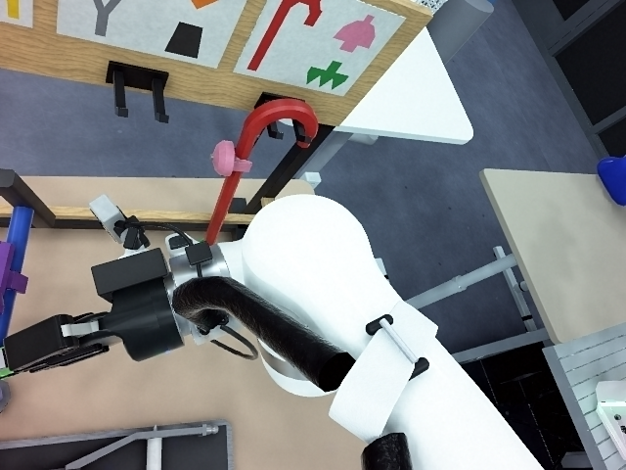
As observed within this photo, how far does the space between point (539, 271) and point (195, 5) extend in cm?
135.9

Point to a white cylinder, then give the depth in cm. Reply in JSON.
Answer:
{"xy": [152, 463], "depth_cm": 56.9}

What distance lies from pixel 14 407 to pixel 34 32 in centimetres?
44.1

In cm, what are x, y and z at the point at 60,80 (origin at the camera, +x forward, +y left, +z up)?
(176.6, 100.4, 61.2)

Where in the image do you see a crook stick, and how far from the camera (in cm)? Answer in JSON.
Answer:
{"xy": [267, 112], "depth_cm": 45.6}

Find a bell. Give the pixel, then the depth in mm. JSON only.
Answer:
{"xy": [229, 163], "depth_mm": 497}

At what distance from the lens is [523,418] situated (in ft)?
5.300

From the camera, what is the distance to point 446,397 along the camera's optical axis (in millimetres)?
231

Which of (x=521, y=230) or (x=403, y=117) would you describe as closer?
(x=403, y=117)

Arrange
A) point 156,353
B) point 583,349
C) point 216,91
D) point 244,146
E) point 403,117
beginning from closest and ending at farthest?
1. point 156,353
2. point 216,91
3. point 244,146
4. point 403,117
5. point 583,349

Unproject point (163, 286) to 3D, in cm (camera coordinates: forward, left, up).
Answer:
(40.0, 13.4, -4.6)

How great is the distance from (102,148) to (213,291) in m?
1.666

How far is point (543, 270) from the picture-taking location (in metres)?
1.421

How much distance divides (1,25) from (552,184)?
177.3 cm

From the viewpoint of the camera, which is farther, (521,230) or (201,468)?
(521,230)

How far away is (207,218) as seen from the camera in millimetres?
632

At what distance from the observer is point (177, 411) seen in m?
0.631

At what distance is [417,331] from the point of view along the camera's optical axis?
0.256 metres

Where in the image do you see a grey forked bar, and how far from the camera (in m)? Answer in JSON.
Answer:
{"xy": [186, 432], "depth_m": 0.600}

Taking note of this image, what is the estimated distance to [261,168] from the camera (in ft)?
6.825

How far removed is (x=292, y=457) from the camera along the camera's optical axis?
68.2 cm
